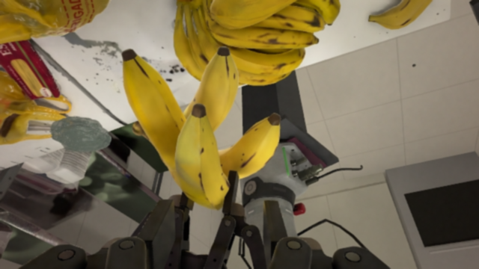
Quick check: fingertips to the surface at <160, 99>, along the approach axis, how far (cm)? No need to be exact. Answer: 9 cm
Quick check: fingertips to the surface at <195, 64>, along the approach axis, how far (cm)? No need to be exact. Answer: 36 cm
Quick check: fingertips to the surface at <227, 152>, along the approach axis, how far (cm)? No need to be exact. Answer: 14 cm
Does the surface at <195, 64> lie left or right of the jaws? Answer: left
The gripper should point straight at the surface at <160, 99>. How far must it move in each in-plane direction (cm)? No need to be exact. Answer: 5 cm left / 5 cm up
